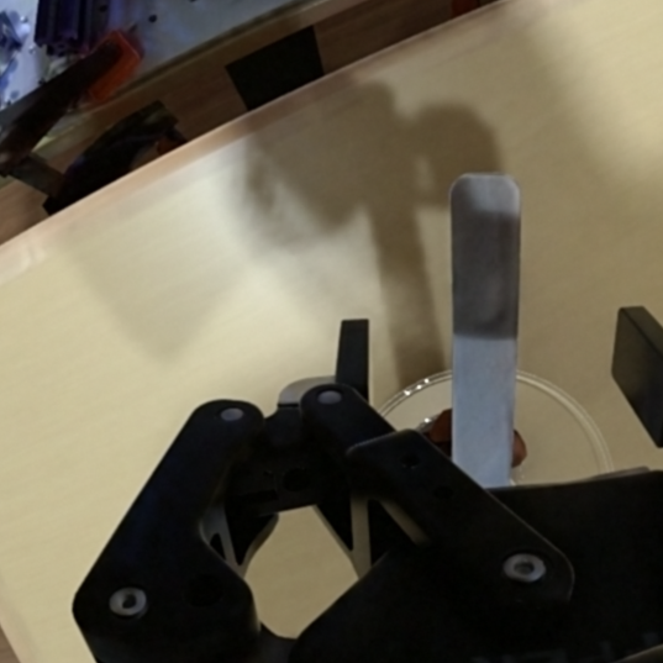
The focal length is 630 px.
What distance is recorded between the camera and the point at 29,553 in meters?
0.27

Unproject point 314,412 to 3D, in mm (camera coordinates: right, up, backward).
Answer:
(-3, -15, -116)

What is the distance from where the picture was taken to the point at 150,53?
0.31 metres

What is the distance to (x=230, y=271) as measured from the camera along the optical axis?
273mm

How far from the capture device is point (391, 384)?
26.3 centimetres

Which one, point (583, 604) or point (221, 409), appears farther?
point (221, 409)

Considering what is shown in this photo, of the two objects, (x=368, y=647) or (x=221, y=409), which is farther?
(x=221, y=409)

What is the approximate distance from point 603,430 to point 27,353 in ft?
0.86

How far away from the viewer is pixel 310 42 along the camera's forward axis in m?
0.55

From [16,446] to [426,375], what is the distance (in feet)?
0.64

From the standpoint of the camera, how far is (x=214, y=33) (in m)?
0.31

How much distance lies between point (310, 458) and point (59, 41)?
29.0 cm

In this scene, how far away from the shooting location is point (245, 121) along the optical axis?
278mm

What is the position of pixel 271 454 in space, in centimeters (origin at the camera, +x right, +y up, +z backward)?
(-1.1, -2.3, -11.6)

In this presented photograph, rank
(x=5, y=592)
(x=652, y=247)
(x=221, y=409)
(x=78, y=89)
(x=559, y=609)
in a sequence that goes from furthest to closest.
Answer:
(x=78, y=89) → (x=5, y=592) → (x=652, y=247) → (x=221, y=409) → (x=559, y=609)

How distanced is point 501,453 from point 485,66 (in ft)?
0.58

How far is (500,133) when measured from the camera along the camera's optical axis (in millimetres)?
264
